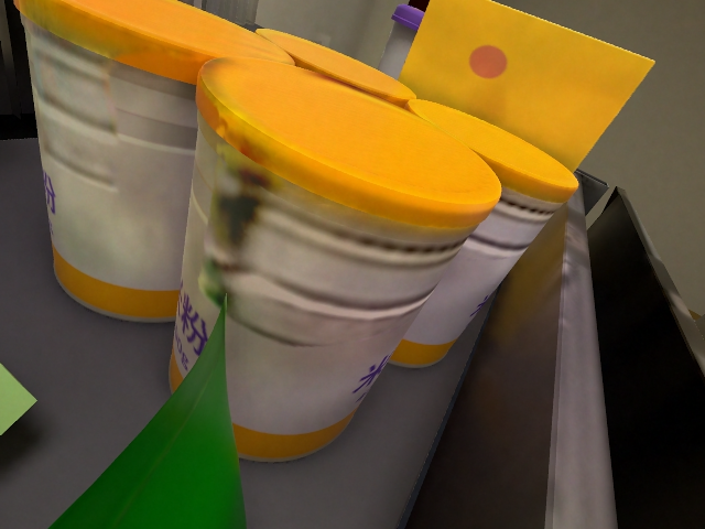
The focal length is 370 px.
Query: the spot at pixel (25, 392) further from lens than the spot at pixel (347, 205)
(yes/no)
Result: Yes
Query: the spot at pixel (213, 108) further from lens than the spot at pixel (402, 298)
(yes/no)
Result: No
Query: the spot at pixel (198, 353) further from lens than the spot at pixel (96, 223)
(yes/no)
Result: No
Query: How far is the spot at pixel (96, 223) to the spot at pixel (438, 244)?
Result: Approximately 5.7 inches
Query: Next, the distance between the spot at pixel (25, 392) and the spot at pixel (347, 205).
Result: Approximately 4.9 inches
Query: what is distance of the spot at pixel (438, 244) to the camera
Result: Approximately 4.0 inches
